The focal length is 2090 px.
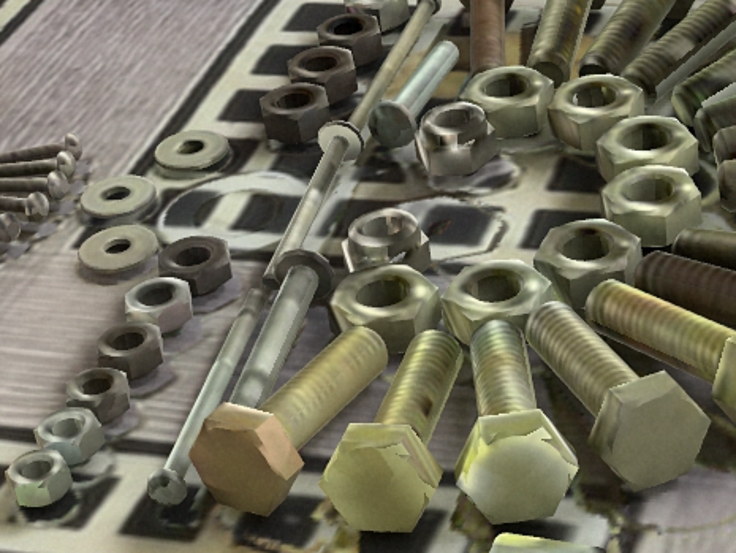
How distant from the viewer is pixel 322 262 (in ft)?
1.253

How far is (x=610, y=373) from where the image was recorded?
0.337m

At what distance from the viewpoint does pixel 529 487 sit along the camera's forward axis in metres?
0.323

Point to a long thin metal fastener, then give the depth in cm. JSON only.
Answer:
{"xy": [349, 144], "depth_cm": 42.7}

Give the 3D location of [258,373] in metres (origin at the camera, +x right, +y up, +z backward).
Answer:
(-0.019, -0.017, -0.360)

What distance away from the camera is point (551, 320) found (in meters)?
0.356

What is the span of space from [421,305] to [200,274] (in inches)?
1.88

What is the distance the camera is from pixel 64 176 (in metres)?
0.433

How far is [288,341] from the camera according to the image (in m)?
0.370

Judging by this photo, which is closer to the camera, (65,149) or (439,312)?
(439,312)

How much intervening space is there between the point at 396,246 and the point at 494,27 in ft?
0.291

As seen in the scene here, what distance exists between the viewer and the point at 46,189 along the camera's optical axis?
433 millimetres

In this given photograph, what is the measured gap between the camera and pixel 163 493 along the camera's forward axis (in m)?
0.341

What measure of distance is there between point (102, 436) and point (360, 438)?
56 mm

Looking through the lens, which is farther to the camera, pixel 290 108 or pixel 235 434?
pixel 290 108

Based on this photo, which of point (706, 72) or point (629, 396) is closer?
point (629, 396)

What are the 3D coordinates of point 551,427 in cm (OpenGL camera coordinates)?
(2.8, -2.3, -32.4)

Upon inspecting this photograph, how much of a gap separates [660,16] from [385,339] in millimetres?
121
